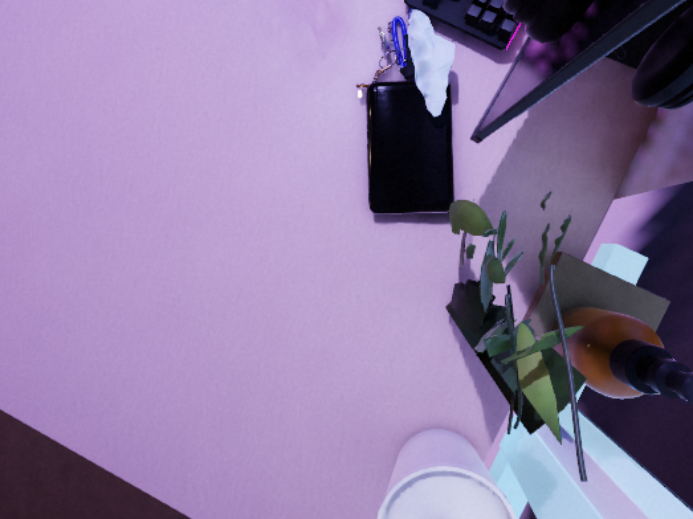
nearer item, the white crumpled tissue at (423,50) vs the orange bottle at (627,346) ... The orange bottle.
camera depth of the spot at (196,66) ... 23.2 inches.
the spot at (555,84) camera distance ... 10.0 inches.
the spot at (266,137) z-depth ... 22.7 inches.
